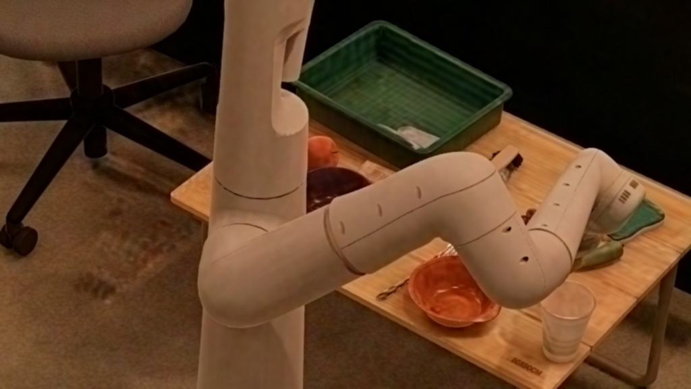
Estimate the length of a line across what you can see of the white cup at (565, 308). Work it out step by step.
Physical size ≈ 13.4 cm
Endpoints: (546, 356), (576, 282)
Size in the image = sqrt((576 - 546)^2 + (356 - 282)^2) = 80 px
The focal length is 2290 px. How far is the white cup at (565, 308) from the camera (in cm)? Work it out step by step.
Distance from the camera = focal length * physical size / size in the image = 2290 * 13.4 / 80 = 383.6 cm
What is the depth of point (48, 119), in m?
4.739
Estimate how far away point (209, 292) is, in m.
3.288
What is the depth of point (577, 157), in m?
3.439
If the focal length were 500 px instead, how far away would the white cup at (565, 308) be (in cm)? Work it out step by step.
Distance from the camera = focal length * physical size / size in the image = 500 * 13.4 / 80 = 83.8 cm
